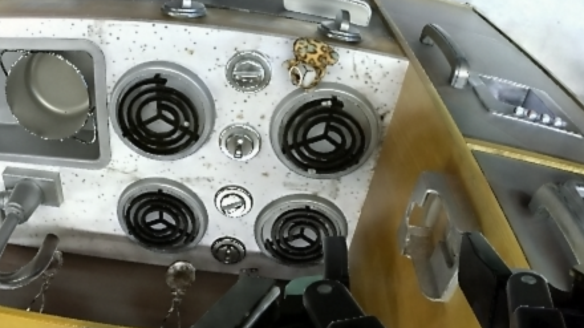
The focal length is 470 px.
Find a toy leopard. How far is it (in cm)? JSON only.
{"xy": [315, 65], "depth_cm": 49.1}
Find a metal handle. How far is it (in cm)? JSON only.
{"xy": [312, 4], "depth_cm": 58.3}
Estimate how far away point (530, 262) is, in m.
0.276
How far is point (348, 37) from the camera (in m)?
0.517
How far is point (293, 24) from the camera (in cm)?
54.6
